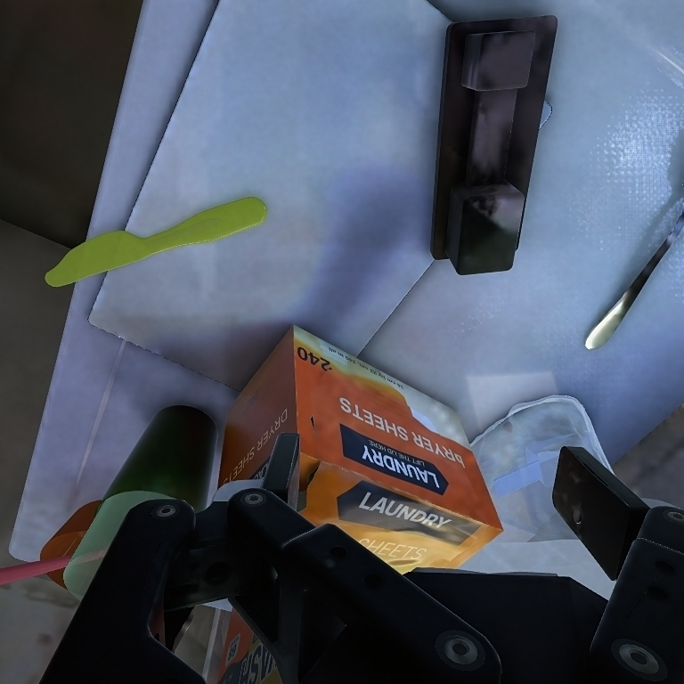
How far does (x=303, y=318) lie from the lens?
0.367 m

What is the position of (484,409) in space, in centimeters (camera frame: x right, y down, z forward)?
(12.9, 6.1, 42.9)

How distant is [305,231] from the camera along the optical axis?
32.9cm

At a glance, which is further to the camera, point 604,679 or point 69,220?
point 69,220

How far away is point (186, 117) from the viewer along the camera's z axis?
287 mm

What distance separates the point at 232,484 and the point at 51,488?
446mm

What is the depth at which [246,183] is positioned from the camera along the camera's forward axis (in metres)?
0.310

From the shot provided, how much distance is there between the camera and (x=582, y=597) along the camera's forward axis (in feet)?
0.293

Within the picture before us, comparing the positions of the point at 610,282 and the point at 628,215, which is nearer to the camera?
the point at 628,215

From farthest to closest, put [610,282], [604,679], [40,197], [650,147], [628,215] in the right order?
[40,197] → [610,282] → [628,215] → [650,147] → [604,679]

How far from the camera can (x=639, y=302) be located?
0.372 meters

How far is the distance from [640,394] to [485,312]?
6.88 inches

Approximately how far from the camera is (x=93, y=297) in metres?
0.359

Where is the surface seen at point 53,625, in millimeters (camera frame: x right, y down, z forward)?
(-386, 380, 638)

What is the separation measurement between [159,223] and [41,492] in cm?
32.8

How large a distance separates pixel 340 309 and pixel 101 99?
107.0 cm

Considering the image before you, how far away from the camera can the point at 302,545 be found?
8.9 centimetres
